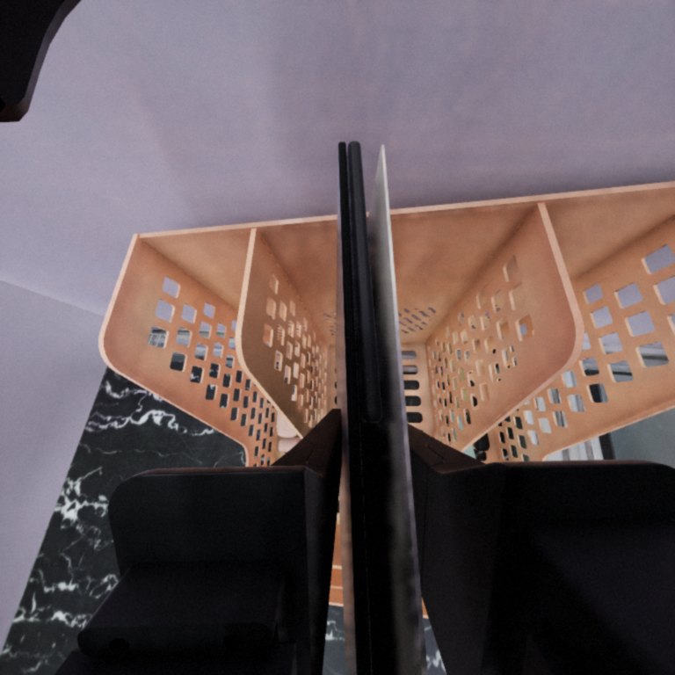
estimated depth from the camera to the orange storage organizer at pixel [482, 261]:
17.0 cm
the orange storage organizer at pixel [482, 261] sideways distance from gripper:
Right: 10.3 cm
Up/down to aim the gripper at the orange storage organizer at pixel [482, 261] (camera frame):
Up
